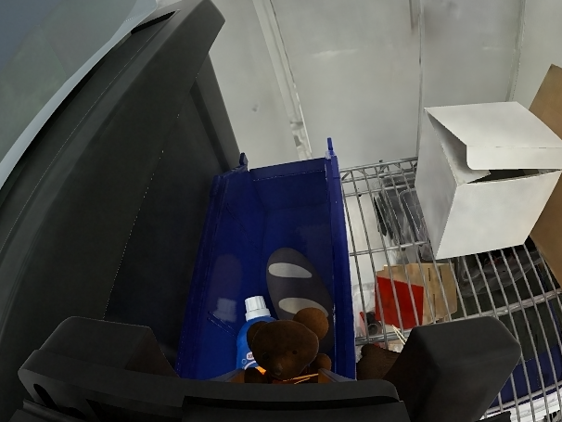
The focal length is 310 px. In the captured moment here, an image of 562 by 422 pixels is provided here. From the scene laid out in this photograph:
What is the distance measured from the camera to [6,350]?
68 millimetres

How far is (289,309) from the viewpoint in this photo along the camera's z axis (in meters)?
0.307

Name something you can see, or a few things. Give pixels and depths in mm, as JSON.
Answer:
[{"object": "white cardboard box", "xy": [462, 156], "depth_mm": 273}, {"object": "brown toy", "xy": [292, 349], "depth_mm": 139}]

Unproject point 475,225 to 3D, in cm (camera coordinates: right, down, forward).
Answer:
(21.7, 1.6, 29.9)

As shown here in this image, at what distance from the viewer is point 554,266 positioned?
28.7cm

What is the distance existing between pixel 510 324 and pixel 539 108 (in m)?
0.523

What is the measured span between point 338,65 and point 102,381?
3.373 feet

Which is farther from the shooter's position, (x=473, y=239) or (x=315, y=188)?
(x=315, y=188)

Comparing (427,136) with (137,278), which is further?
(427,136)

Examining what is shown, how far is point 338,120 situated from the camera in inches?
42.38

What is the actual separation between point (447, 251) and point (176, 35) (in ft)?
1.217

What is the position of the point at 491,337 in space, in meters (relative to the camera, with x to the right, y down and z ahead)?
(0.037, 0.022, 0.042)

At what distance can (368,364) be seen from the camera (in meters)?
0.272

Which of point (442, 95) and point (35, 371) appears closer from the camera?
point (35, 371)

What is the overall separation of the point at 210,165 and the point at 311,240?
16.3cm

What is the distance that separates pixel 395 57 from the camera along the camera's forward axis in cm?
88.4

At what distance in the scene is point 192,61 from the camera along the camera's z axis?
0.234 metres

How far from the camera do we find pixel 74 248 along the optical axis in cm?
10.8
